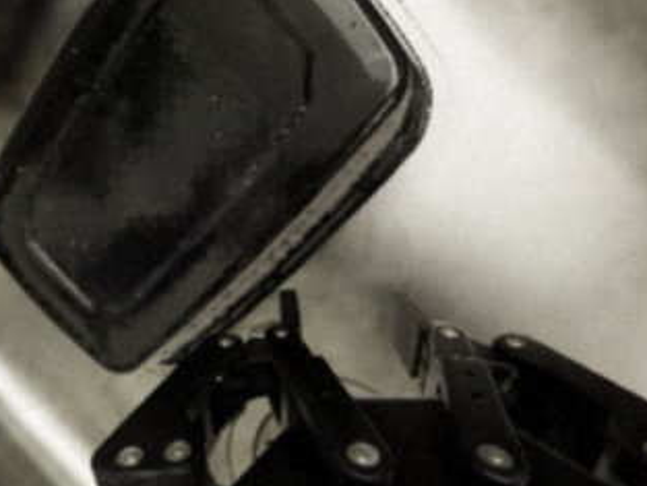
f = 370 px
<question>Can you tell me which is farther away, point (555, 19) or the black plastic takeaway tray at (120, 114)?
(A) point (555, 19)
(B) the black plastic takeaway tray at (120, 114)</question>
<answer>A</answer>
<question>Can you tell me which is farther away, point (325, 435) or point (538, 21)?
(A) point (325, 435)
(B) point (538, 21)</question>
<answer>B</answer>
<question>Can you tell me which is farther away, point (435, 404) or point (623, 164)?
(A) point (435, 404)
(B) point (623, 164)</question>
<answer>B</answer>
